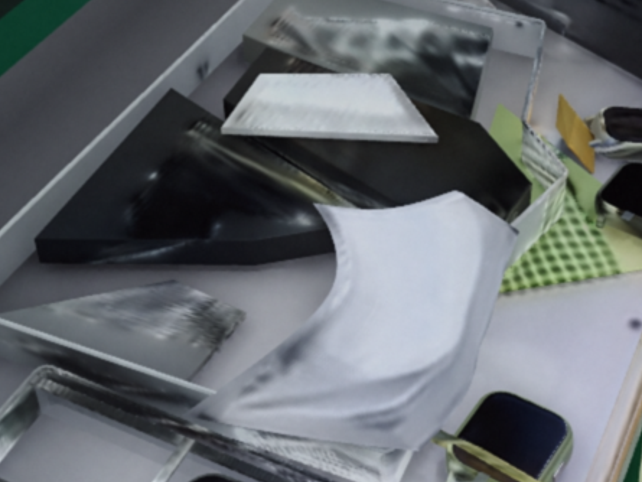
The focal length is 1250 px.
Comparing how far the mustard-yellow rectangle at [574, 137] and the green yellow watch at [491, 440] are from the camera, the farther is the mustard-yellow rectangle.
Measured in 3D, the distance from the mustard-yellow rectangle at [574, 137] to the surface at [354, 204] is 13 cm.
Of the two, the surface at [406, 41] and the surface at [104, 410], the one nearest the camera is the surface at [104, 410].
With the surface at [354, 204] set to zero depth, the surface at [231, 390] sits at -11 cm.
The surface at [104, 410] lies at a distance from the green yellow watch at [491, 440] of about 16 cm.
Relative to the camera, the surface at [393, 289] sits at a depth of 54 cm.
